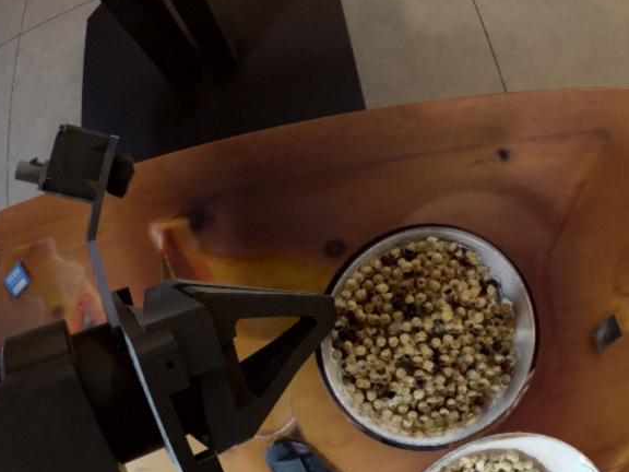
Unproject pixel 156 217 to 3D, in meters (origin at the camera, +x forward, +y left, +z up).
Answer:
(0.266, 0.103, 0.013)

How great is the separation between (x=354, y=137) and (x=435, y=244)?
0.300 ft

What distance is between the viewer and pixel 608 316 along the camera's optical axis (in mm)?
235

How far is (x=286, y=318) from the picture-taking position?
252 millimetres

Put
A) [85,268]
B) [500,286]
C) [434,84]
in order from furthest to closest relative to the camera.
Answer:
[434,84] → [85,268] → [500,286]

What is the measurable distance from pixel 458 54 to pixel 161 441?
1.158 m

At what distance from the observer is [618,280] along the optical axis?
0.237m

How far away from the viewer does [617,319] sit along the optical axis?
234 millimetres

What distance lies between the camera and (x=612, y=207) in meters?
0.243

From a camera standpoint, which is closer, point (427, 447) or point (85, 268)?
point (427, 447)

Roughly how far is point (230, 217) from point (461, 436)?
18.4cm

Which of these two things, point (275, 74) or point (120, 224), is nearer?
point (120, 224)

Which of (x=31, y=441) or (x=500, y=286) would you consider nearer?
(x=31, y=441)

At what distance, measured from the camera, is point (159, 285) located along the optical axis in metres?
0.183

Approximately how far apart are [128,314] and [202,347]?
0.128 ft

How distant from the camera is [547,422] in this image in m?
0.230

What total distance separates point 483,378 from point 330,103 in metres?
0.678

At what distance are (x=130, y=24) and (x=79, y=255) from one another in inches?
19.77

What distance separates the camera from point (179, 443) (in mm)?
119

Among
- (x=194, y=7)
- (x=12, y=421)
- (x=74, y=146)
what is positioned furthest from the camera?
(x=194, y=7)

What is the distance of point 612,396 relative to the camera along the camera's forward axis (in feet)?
0.747

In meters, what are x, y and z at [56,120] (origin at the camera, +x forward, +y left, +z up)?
(1.118, 0.795, 0.362)

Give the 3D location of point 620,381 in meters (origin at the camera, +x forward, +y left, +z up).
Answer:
(0.228, -0.211, -0.099)
